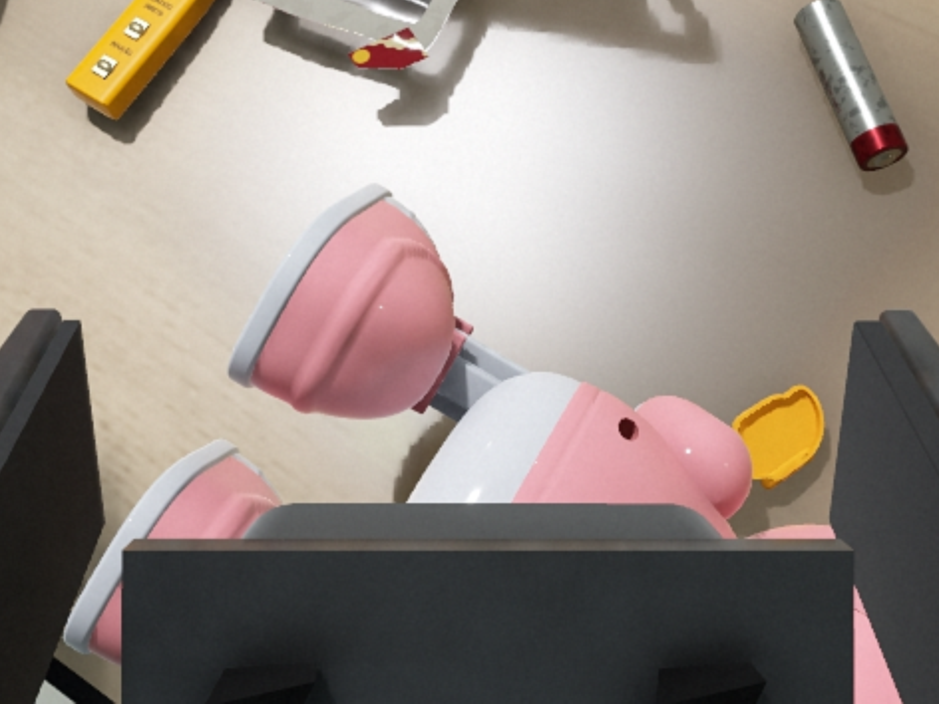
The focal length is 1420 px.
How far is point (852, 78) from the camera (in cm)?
38.5
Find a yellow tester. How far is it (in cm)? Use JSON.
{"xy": [122, 50], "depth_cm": 43.0}
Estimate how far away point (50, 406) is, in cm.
15.1
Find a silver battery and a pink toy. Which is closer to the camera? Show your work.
Silver battery: at (874, 132), depth ≈ 37.9 cm
Pink toy: at (323, 352), depth ≈ 27.0 cm
Compare the depths: 27.0 < 37.9
Closer to the camera: pink toy
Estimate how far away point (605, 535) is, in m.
0.062
